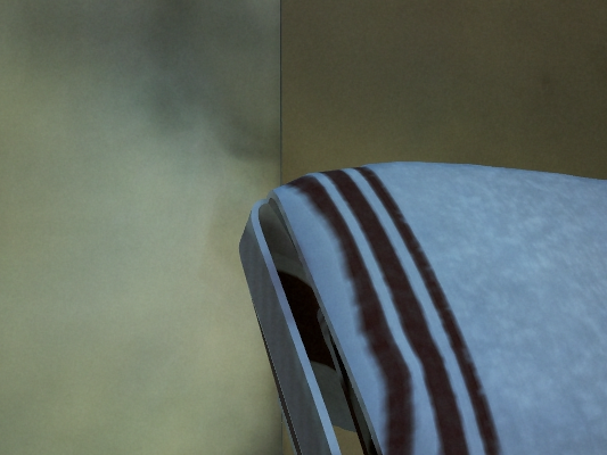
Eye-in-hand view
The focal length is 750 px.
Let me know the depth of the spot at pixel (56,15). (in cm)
about 63.8 cm
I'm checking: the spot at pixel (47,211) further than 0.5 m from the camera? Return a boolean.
true
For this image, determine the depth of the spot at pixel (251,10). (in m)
about 0.738 m
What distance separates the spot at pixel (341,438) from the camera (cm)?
about 72.5 cm
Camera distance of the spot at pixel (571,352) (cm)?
about 14.2 cm
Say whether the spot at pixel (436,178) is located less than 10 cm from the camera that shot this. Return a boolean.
false
